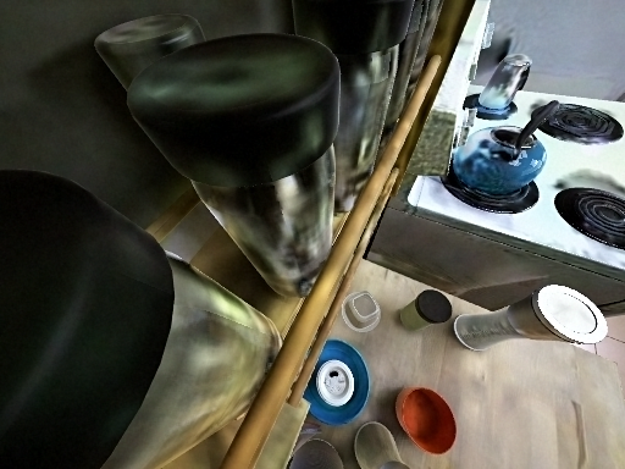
[INFO] the shiny cylindrical container located at x=508, y=77 / the spice jar located at x=259, y=165 distance: 41.4 inches.
[INFO] measured depth of the shiny cylindrical container located at x=508, y=77: 26.7 inches.
[INFO] depth reading for the blue kettle located at x=484, y=154: 19.7 inches.
[INFO] measured depth of the orange cup located at x=432, y=418: 13.0 inches.
